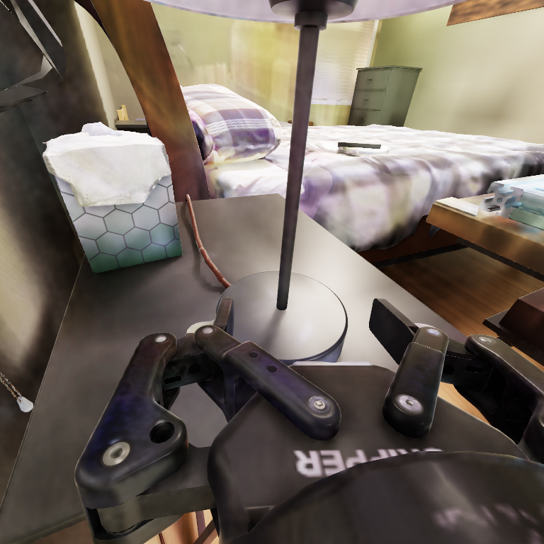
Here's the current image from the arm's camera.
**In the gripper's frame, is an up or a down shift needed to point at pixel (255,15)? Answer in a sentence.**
For pointing at pixel (255,15), the required vertical shift in the gripper frame is up.

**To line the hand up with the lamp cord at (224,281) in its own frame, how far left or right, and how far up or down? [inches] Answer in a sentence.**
To line the gripper up with the lamp cord at (224,281) in its own frame, it should move 2.6 inches to the left and 1.2 inches down.

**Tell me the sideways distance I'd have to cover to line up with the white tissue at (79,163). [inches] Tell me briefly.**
For the white tissue at (79,163): 7.6 inches to the left.

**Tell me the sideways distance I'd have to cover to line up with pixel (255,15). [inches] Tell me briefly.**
For pixel (255,15): 1.1 inches to the left.

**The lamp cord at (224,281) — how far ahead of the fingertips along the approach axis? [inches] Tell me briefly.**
4.7 inches along the approach axis.

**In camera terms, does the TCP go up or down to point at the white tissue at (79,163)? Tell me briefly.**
In the picture, up.

